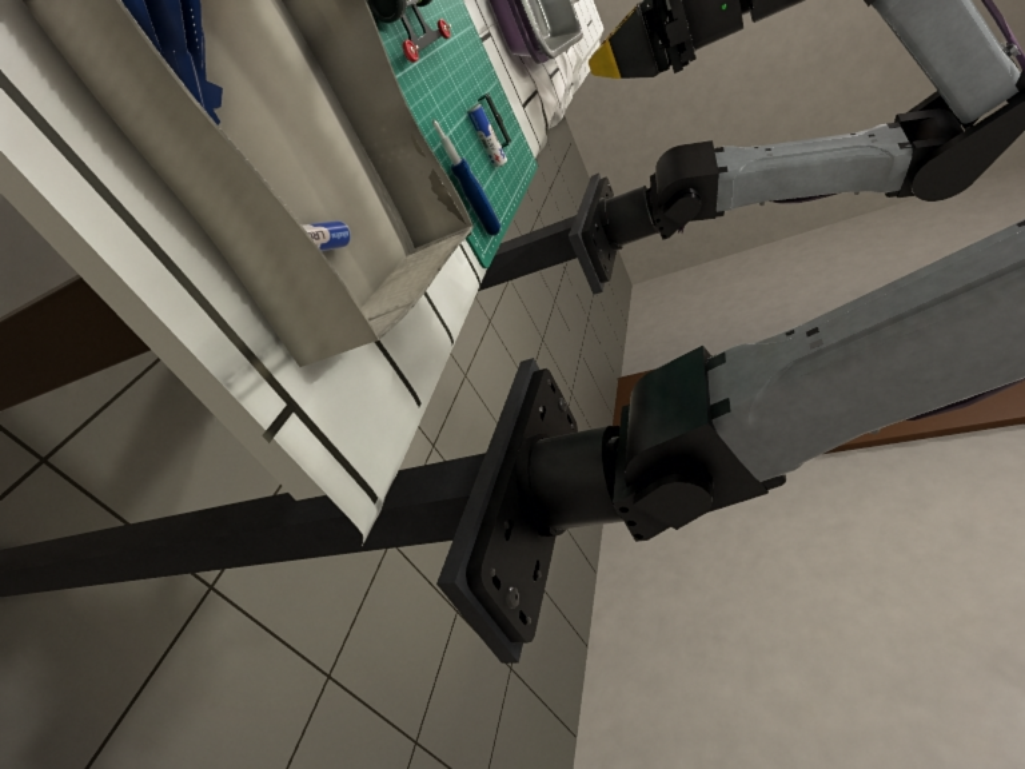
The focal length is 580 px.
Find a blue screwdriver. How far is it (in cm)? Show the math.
Position in the image: (462, 166)
Endpoints: (433, 118), (497, 234)
Size in pixels = √((497 − 433)² + (234 − 118)²) = 132 px
True size ≈ 9.2 cm
Depth = focal length × true size / size in pixels = 580 × 9.2 / 132 = 40.4 cm
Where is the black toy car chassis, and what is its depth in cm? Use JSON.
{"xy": [409, 46], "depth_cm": 37.7}
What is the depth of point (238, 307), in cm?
23.3
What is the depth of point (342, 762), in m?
1.15
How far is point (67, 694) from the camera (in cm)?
78.4
